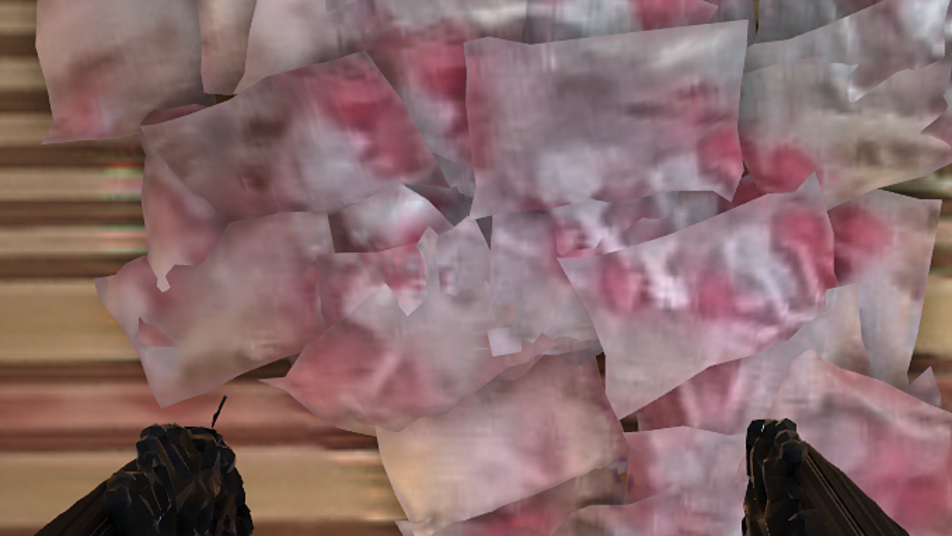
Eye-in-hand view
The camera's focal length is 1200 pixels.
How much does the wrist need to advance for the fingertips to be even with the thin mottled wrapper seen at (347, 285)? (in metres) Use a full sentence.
The approach depth from the fingertips to the thin mottled wrapper seen at (347, 285) is about 0.091 metres.
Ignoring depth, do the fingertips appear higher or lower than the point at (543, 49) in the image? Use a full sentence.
In the image, the fingertips appear lower than the point at (543, 49).
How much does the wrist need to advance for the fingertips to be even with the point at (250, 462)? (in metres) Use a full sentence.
The approach depth from the fingertips to the point at (250, 462) is about 0.091 metres.
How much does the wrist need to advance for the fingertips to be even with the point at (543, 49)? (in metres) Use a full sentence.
The approach depth from the fingertips to the point at (543, 49) is about 0.092 metres.
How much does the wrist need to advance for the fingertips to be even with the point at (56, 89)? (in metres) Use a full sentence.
The approach depth from the fingertips to the point at (56, 89) is about 0.108 metres.
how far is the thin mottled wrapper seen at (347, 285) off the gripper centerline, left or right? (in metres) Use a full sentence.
In the left-right direction, the thin mottled wrapper seen at (347, 285) is displaced from the claw by 0.028 metres left.
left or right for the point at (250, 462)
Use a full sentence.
In the photo, the point at (250, 462) is found to the left of the gripper.
